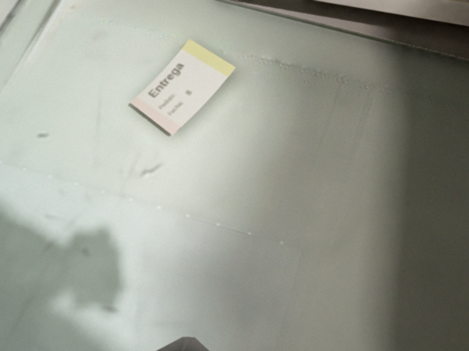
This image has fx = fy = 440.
- L/R offset from the jaws to the delivery slip located at 173,101: Left by 0.02 meters
- forward gap from the jaw tips along the approach axis to the delivery slip located at 173,101: 0.14 meters
- pixel 144,110 sideways distance from gripper: Left by 0.04 meters
- fingertip advance needed to reach pixel 190,115: 0.14 meters
